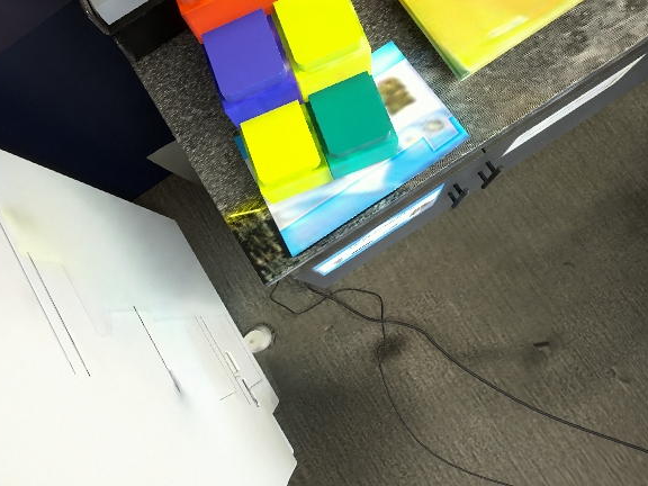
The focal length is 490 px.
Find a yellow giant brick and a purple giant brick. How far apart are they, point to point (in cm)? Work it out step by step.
Yellow giant brick: at (327, 36), depth ≈ 57.9 cm
Purple giant brick: at (248, 81), depth ≈ 58.8 cm
Difference in the image plane ≈ 10.8 cm
Depth difference = 58.8 - 57.9 = 0.9 cm
Straight-line distance = sqrt(difference in the image plane^2 + depth difference^2) = sqrt(10.8^2 + 0.9^2) = 10.8 cm
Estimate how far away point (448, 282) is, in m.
1.498
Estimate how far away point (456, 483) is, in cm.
143.3
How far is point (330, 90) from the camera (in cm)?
63.9
